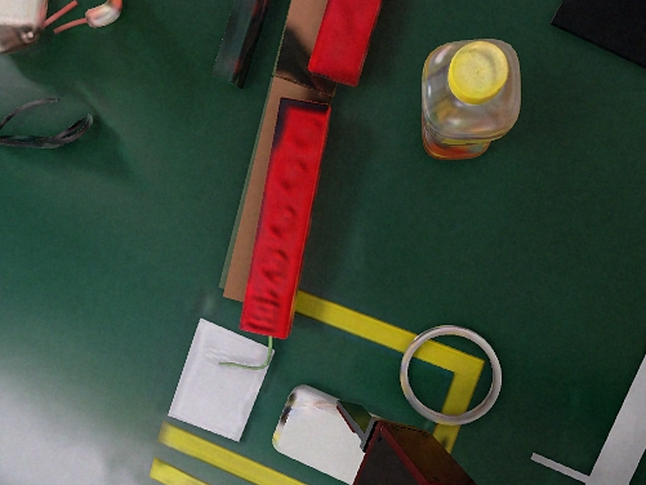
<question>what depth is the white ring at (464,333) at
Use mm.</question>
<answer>537 millimeters</answer>
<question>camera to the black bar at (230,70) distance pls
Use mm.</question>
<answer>532 millimeters</answer>
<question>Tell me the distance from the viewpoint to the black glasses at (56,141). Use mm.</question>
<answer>576 millimeters</answer>
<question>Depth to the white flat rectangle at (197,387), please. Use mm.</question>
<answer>591 millimeters</answer>
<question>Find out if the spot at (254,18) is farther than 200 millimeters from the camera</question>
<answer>Yes</answer>
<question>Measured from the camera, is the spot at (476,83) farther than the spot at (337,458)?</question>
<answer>No</answer>
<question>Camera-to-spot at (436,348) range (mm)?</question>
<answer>552 millimeters</answer>
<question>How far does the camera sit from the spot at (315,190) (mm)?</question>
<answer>528 millimeters</answer>
